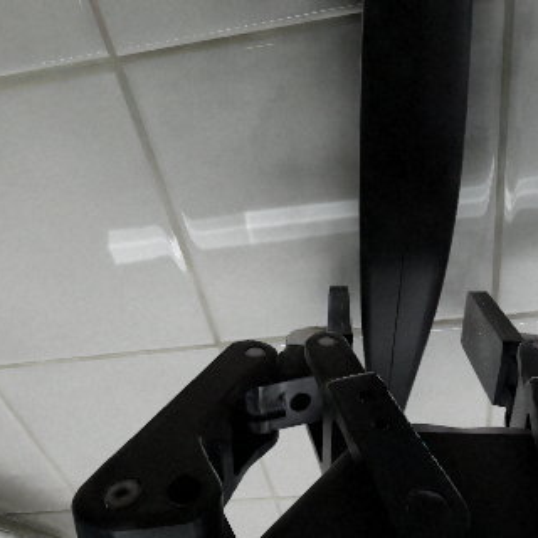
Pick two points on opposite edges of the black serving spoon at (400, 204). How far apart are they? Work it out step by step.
Physical size ≈ 2.7 cm
Endpoints: (358, 203), (457, 207)
Size in the image = sqrt((457 - 358)^2 + (207 - 203)^2) = 99 px
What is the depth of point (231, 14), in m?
0.129
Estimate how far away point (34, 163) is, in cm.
15.6
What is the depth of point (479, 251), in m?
0.167
